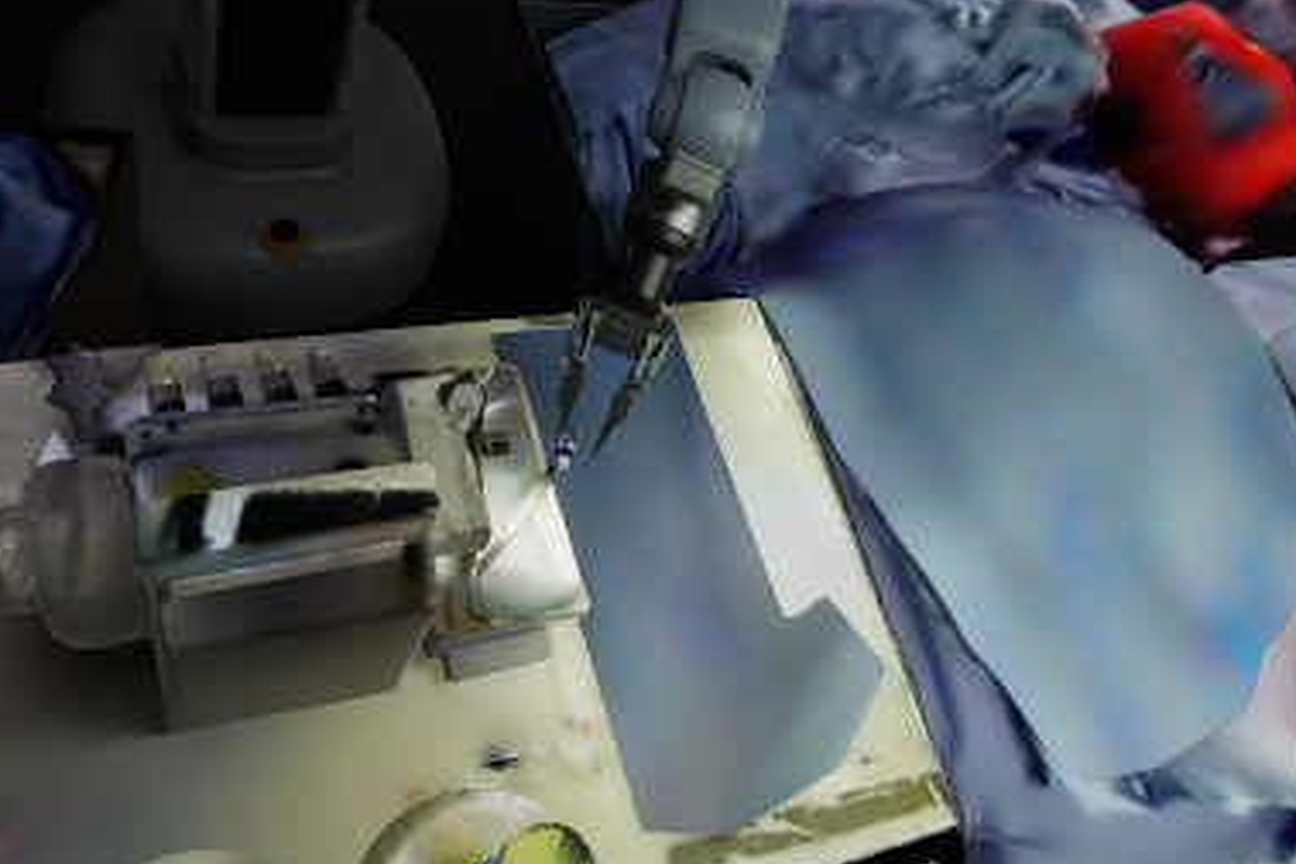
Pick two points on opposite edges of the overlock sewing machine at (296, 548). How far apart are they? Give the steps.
Actual span ≈ 29.9 cm
Endpoints: (38, 596), (490, 513)
Apparent span = √((490 - 38)² + (596 - 513)²) = 460 px
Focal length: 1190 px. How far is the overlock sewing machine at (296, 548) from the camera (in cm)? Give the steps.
Depth = focal length × actual span / apparent span = 1190 × 29.9 / 460 = 77.3 cm
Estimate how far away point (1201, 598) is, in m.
1.183
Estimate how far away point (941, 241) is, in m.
1.357
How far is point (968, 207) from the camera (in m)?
1.408
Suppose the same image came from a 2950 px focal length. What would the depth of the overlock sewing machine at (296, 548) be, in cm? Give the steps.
Depth = focal length × actual span / apparent span = 2950 × 29.9 / 460 = 191.8 cm
